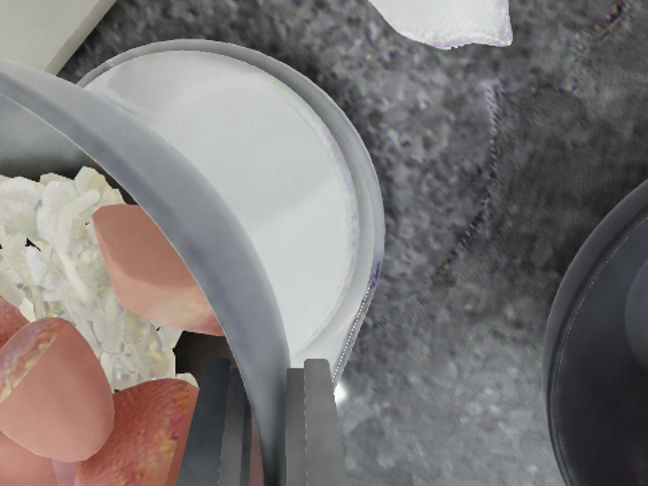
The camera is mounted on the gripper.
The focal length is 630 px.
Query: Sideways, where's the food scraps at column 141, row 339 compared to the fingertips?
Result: Left by 3.6 centimeters
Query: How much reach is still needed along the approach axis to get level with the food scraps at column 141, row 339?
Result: Approximately 4.7 centimeters
